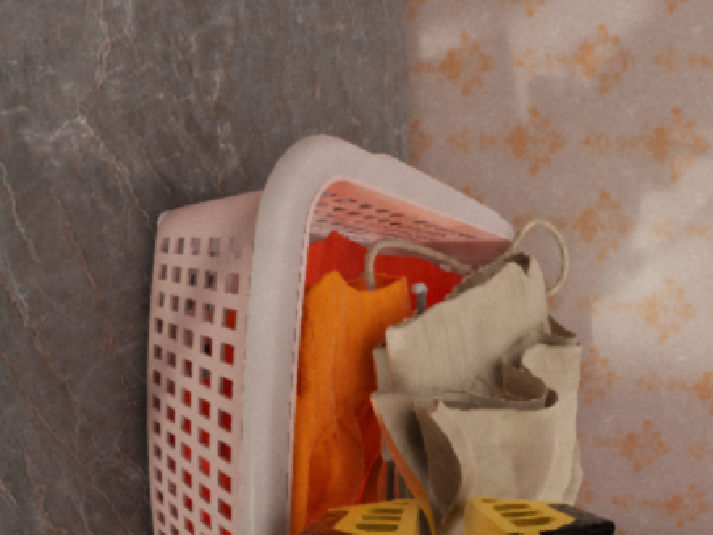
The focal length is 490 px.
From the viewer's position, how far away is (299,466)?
0.14m

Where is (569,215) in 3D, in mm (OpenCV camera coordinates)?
(183, -43, 396)

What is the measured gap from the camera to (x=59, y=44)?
0.15 meters

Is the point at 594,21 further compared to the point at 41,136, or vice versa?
the point at 594,21

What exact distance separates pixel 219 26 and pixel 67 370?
0.564ft

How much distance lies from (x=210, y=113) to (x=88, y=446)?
16.2cm

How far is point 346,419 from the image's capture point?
7.03 inches

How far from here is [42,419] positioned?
0.16 m

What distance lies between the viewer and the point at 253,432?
0.12 meters

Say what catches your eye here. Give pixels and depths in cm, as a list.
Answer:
- light pink plastic basket [272, 290]: 12.3 cm
- beige shorts [508, 429]: 20.0 cm

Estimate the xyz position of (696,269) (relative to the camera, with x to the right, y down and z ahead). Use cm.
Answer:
(28.3, 0.7, 34.6)

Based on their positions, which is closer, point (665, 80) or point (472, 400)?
point (472, 400)

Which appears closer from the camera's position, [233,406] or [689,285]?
[233,406]

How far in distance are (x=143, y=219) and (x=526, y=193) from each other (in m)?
0.32

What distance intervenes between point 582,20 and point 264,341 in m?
0.38

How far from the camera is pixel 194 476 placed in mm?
171

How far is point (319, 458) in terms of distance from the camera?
15.5cm

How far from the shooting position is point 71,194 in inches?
6.62
